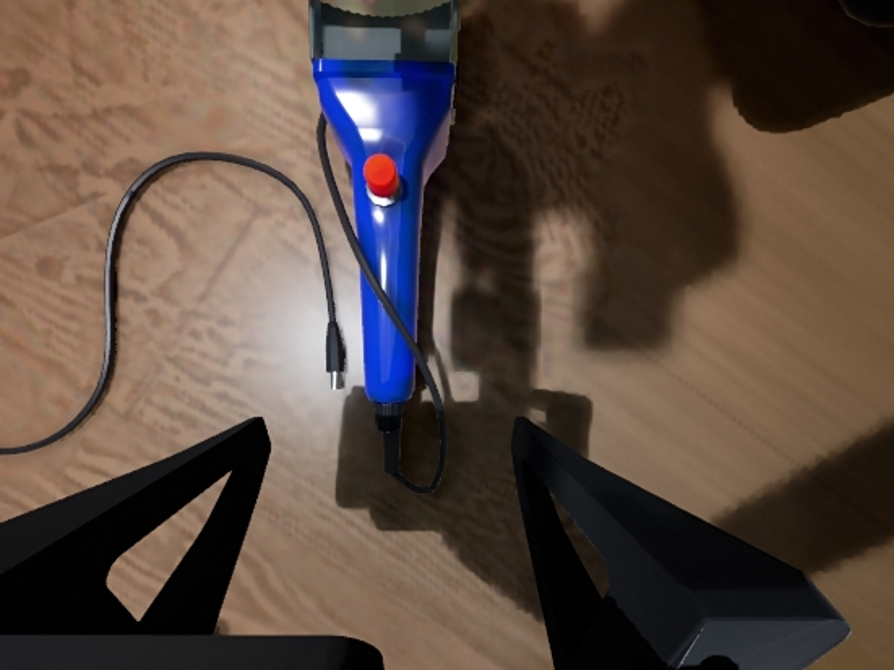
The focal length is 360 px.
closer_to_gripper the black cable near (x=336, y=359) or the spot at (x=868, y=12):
the black cable near (x=336, y=359)
